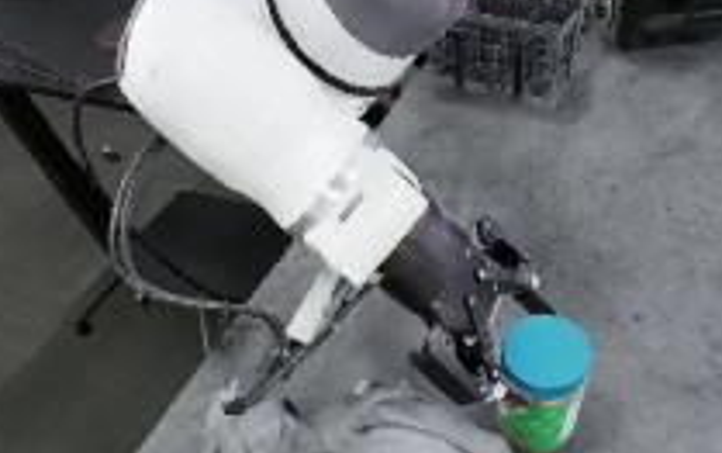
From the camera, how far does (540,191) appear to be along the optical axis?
2.391ft

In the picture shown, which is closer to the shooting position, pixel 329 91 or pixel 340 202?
pixel 340 202

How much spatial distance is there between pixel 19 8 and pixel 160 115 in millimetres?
1157

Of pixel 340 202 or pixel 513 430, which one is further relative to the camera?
pixel 513 430

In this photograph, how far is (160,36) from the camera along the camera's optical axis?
1.106ft

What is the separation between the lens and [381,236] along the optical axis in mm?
310

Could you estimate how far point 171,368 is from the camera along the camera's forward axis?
183.5 centimetres

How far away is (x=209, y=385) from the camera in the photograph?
589 millimetres

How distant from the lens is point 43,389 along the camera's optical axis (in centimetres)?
186.2

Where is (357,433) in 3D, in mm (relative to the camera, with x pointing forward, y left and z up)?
(404, 0, -161)

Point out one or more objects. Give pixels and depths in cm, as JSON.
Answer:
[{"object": "peanut butter jar", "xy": [519, 430], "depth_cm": 43.3}]

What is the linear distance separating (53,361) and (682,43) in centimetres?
197.4

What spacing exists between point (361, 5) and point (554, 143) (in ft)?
1.794

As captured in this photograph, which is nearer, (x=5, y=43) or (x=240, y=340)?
(x=240, y=340)

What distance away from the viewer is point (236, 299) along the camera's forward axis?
64.01 inches

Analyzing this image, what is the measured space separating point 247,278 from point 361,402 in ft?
4.191

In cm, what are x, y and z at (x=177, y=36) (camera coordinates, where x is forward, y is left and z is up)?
(33.7, 8.6, 9.0)

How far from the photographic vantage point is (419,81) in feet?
3.197
